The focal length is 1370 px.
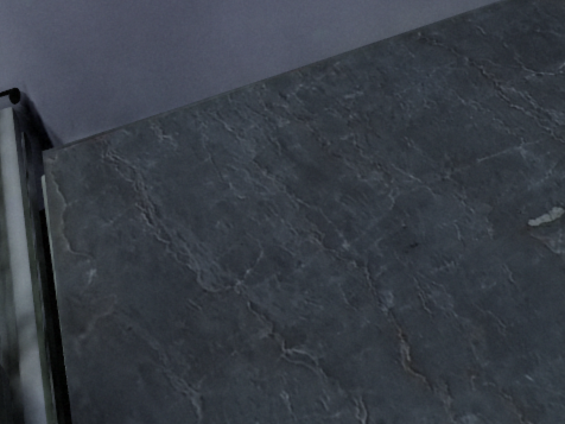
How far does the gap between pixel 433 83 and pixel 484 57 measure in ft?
0.10

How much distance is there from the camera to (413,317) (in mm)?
591

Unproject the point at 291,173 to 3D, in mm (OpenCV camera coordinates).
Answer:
(4, -19, 680)

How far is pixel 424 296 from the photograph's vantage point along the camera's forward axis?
59.9cm

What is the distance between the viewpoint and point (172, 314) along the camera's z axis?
629 mm

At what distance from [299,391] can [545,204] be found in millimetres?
144

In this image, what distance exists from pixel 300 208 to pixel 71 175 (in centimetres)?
13.7

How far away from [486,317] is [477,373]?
0.03 m

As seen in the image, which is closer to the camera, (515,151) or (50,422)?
(50,422)

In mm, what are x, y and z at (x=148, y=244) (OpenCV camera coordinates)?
(-65, 16, 668)

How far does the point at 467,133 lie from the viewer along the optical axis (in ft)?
2.20

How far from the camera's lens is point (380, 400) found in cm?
56.2

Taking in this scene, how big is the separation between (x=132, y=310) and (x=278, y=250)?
0.07 meters

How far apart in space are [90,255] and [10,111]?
0.15 meters

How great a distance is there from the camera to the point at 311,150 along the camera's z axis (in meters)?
0.69

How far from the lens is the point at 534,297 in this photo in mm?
583

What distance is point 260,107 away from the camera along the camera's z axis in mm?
725

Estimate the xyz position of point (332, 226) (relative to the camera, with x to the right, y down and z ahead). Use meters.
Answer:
(0.024, 0.007, 0.645)

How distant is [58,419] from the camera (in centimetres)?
62.7
